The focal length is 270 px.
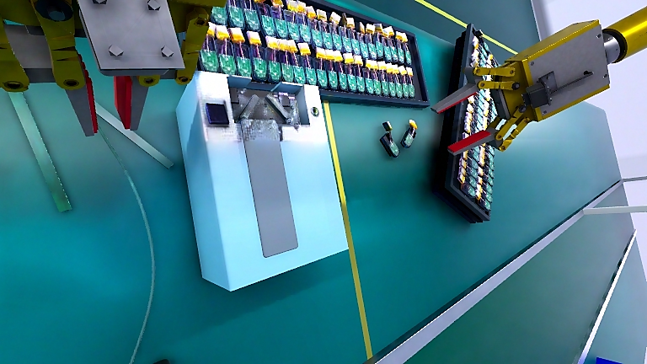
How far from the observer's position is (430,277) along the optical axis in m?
0.523

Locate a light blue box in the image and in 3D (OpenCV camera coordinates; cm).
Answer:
(277, 167), at (-4.3, -1.4, 25.7)

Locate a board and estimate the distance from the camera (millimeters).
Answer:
[259, 55], 348 millimeters

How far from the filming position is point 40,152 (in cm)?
22.8

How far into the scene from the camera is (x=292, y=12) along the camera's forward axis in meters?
0.395

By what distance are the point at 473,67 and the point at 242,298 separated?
1.348 feet

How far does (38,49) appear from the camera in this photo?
128mm

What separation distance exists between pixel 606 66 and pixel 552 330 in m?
0.855

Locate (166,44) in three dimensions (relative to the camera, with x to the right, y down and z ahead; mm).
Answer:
(-59, -52, 103)

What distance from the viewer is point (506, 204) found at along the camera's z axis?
79.2 cm

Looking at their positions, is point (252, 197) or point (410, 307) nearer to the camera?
point (252, 197)

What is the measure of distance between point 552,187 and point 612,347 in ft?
2.845

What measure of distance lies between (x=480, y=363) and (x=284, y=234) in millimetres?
594

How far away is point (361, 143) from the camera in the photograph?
1.528 feet

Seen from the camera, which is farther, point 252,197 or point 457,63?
point 457,63

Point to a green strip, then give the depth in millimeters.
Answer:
(53, 181), 230 millimeters

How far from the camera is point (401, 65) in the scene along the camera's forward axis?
0.566m

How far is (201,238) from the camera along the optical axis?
10.64 inches

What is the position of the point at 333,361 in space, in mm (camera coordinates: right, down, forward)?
(13, 240, 367)

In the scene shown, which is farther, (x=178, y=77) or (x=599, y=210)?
(x=599, y=210)
